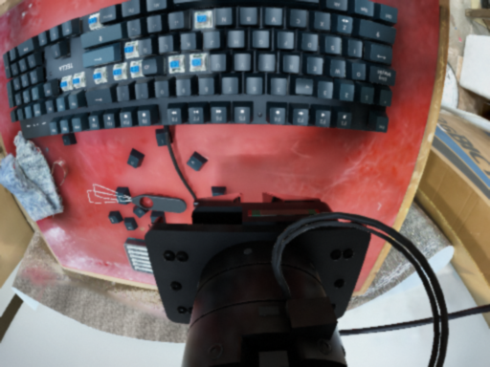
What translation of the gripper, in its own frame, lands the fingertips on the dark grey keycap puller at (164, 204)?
left 10.7 cm / down 3.8 cm / forward 7.5 cm
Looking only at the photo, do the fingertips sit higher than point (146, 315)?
yes
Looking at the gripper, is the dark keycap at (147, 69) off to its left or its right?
left
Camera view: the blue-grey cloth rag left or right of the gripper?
left
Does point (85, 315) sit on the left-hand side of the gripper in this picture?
yes
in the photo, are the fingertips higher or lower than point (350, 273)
higher
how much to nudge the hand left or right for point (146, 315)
left 19.3 cm
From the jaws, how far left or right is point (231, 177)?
left 2.2 cm
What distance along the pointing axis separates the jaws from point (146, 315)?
8.3 cm
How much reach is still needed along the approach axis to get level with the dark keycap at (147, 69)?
1.5 cm
